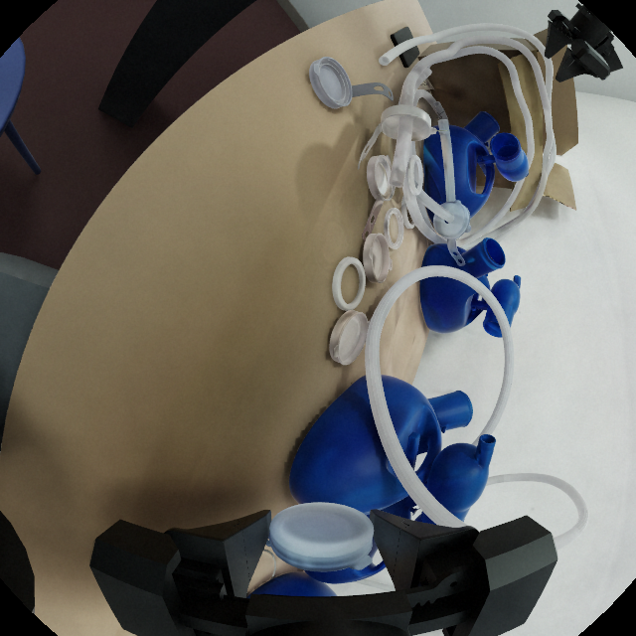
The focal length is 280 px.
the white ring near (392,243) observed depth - 37.6 cm
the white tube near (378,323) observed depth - 32.1 cm
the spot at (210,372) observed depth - 18.9 cm
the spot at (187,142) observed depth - 14.2 cm
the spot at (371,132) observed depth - 30.3 cm
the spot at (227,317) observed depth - 19.4 cm
